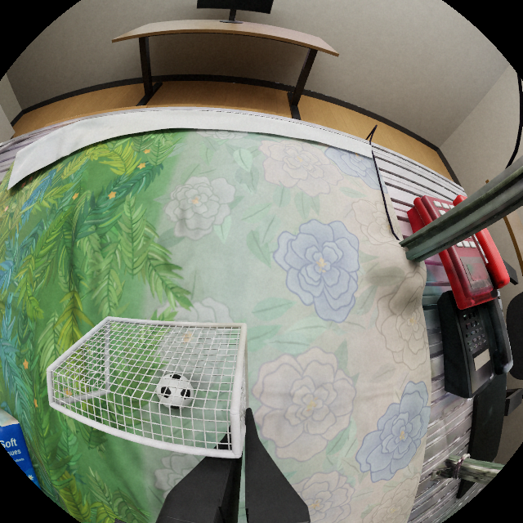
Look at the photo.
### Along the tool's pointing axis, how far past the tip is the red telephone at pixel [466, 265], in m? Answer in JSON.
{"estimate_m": 0.109}

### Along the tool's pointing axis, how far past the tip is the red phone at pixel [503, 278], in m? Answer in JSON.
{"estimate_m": 0.083}

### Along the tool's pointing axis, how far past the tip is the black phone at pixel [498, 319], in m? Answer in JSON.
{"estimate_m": 0.103}

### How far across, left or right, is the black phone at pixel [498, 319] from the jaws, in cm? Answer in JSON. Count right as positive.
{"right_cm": 42.9}

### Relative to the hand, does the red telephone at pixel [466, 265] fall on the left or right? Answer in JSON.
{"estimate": "right"}

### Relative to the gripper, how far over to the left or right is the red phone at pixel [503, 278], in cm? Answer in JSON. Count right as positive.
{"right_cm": 39.9}

